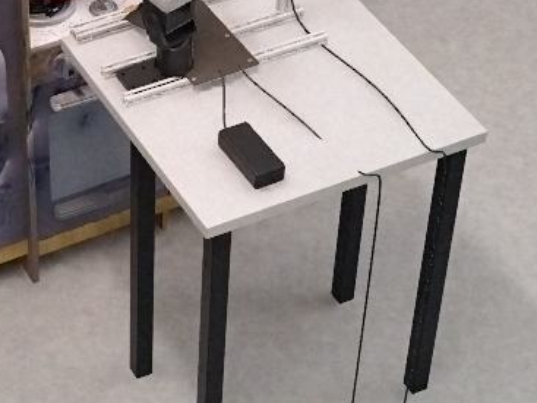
* **width of the power supply box (cm):** 6
